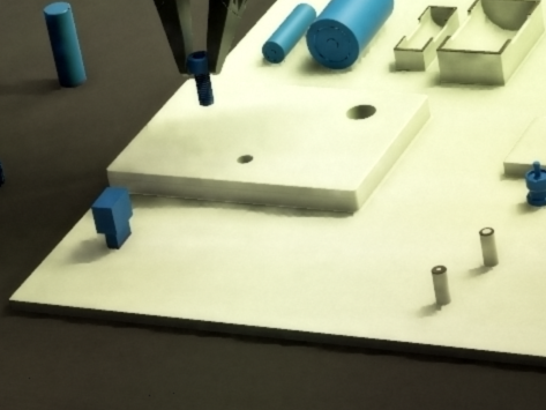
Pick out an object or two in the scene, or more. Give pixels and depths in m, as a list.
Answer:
- thin blue cylinder [290, 35]: 1.748 m
- blue screw [199, 67]: 1.592 m
- large blue cylinder [342, 31]: 1.710 m
- blue rectangular plug [112, 222]: 1.575 m

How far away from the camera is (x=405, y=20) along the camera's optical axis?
1.767 m

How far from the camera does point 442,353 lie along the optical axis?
145.6cm

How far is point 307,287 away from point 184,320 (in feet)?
0.213

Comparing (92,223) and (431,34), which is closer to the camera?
(92,223)

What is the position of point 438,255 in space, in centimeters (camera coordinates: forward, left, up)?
(152.7, -8.4, -2.6)

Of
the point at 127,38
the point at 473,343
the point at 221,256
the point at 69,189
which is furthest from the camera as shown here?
the point at 127,38

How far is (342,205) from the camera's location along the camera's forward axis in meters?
1.580

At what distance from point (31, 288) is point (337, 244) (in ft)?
0.529

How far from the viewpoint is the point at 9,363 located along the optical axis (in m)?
1.517

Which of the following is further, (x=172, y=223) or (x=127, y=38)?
(x=127, y=38)

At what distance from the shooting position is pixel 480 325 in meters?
1.464

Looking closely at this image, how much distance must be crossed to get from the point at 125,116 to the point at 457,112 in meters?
0.202

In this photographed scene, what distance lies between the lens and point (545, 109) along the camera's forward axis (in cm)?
164.4

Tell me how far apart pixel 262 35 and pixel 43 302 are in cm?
29.6

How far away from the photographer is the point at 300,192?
1587mm

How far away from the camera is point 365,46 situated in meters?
1.724

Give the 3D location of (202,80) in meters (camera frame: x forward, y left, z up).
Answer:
(1.599, 0.037, 0.066)
